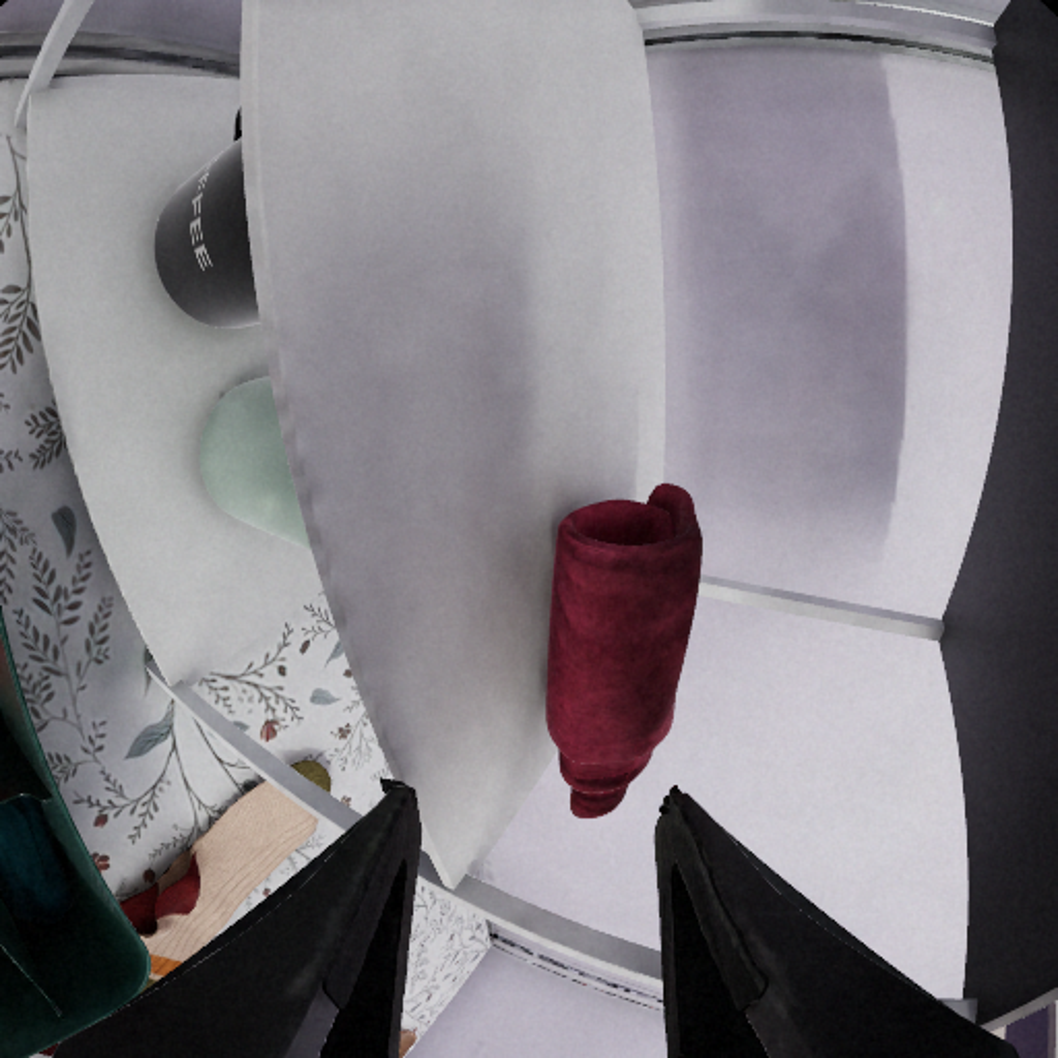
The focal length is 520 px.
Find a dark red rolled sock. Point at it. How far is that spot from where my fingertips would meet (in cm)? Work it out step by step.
Where the fingertips would meet: at (538, 822), depth: about 8.8 cm
Dark red rolled sock: at (610, 645), depth: about 12.2 cm
Ahead = object depth - fingertip depth = 12.2 - 8.8 = 3.4 cm
Right of the fingertips: about 1.8 cm
Down from the fingertips: about -2.8 cm
Distance = sqrt(ahead^2 + right^2 + down^2) = sqrt(3.4^2 + 1.8^2 + (-2.8)^2) = 4.8 cm
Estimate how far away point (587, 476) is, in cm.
15.8
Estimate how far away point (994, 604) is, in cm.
14.3
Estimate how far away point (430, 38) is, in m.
0.06
